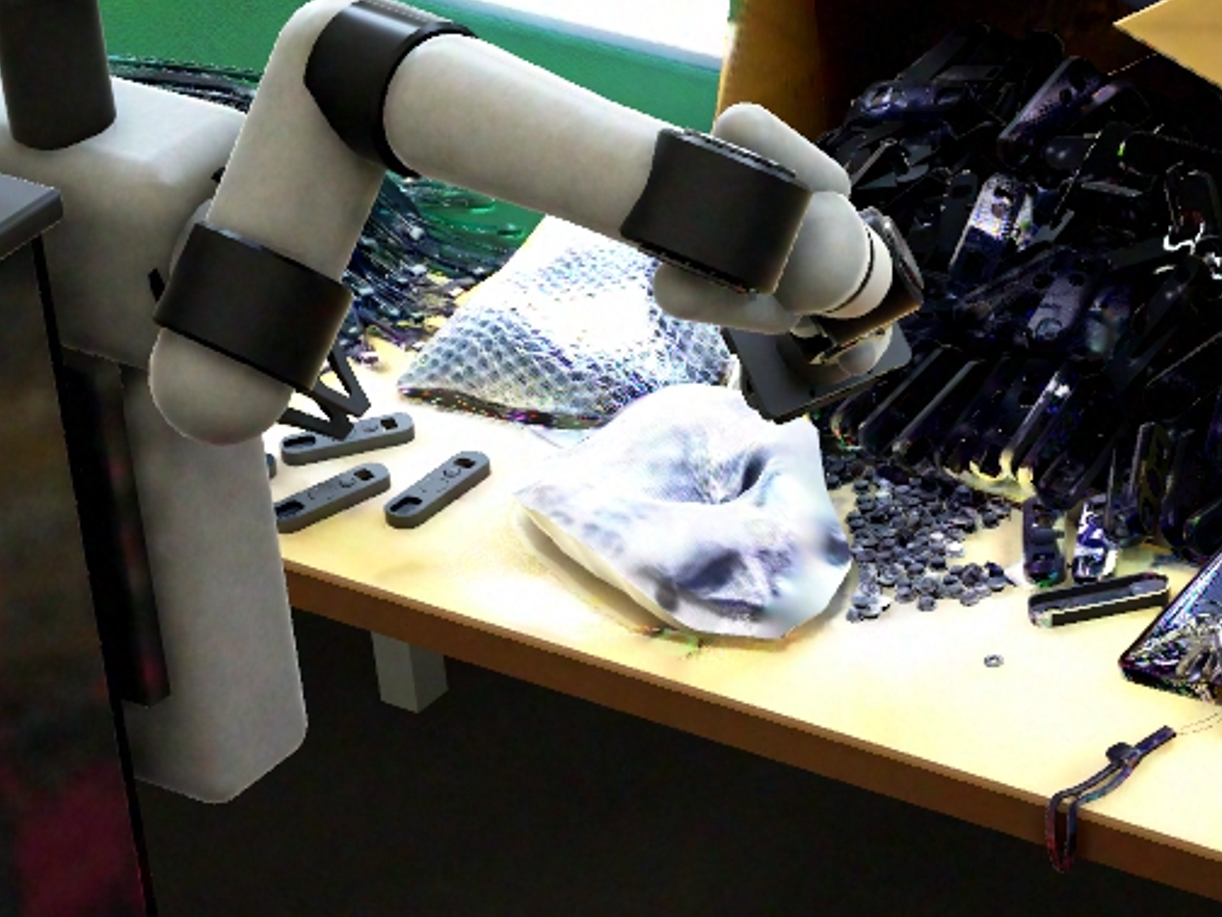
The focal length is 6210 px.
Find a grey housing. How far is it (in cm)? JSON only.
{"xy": [309, 447], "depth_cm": 412.2}
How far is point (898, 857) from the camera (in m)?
4.943
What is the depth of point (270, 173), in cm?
336.0
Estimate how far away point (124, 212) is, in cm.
339.2
